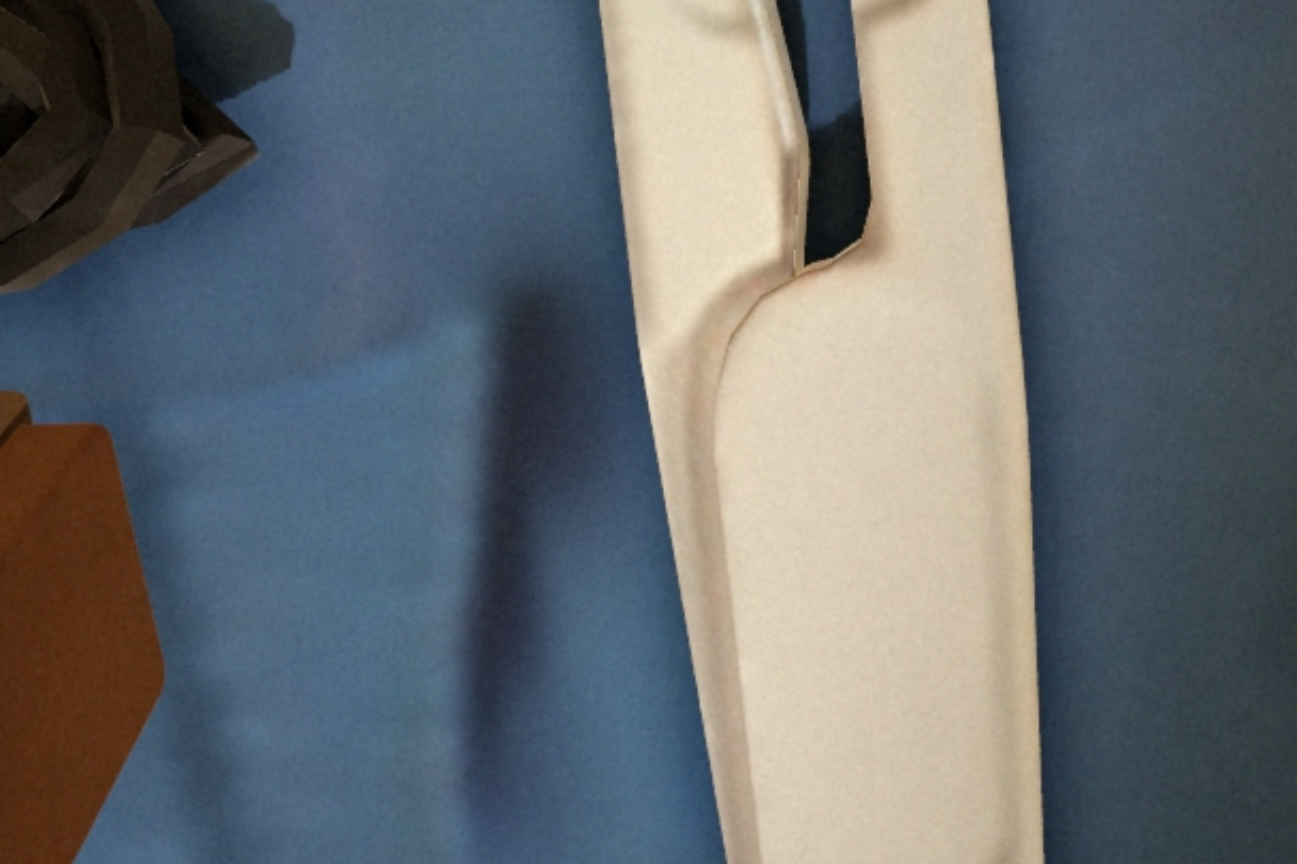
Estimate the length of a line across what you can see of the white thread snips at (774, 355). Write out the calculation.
True size ≈ 2.1 cm
Opposite edges: (642, 371), (1019, 327)
Size in the image = √((1019 - 642)² + (371 - 327)²) = 380 px
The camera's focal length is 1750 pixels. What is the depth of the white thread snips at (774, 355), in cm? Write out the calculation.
Depth = focal length · true size / size in the image = 1750 · 2.1 / 380 = 9.7 cm
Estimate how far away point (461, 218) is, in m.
0.108
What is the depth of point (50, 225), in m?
0.096
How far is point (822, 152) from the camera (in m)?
0.106
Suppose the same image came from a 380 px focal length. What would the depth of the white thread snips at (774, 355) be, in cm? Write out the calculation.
Depth = focal length · true size / size in the image = 380 · 2.1 / 380 = 2.1 cm
